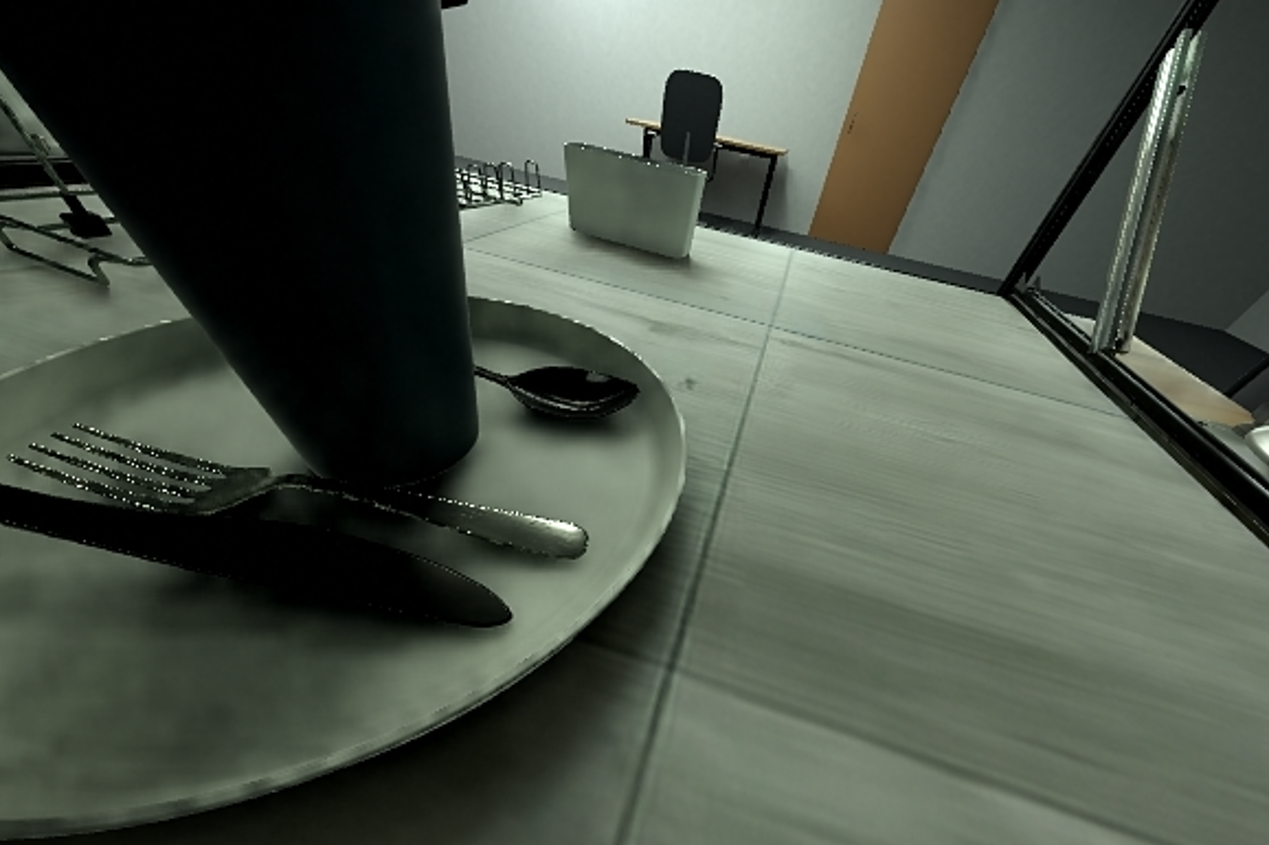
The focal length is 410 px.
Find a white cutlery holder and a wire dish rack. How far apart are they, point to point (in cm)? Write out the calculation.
White cutlery holder: pixel (615, 205), depth ~ 45.4 cm
Wire dish rack: pixel (82, 222), depth ~ 27.6 cm
Offset across the image ~ 35.2 cm
Depth offset = 45.4 - 27.6 = 17.8 cm
Distance = sqrt(offset across the image**2 + depth offset**2) = sqrt(35.2**2 + 17.8**2) = 39.4 cm
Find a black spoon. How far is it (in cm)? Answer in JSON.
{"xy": [587, 387], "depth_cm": 22.7}
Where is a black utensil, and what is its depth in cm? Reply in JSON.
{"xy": [361, 567], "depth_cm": 12.9}
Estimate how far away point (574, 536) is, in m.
0.16
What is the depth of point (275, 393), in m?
0.12
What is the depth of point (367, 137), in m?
0.10
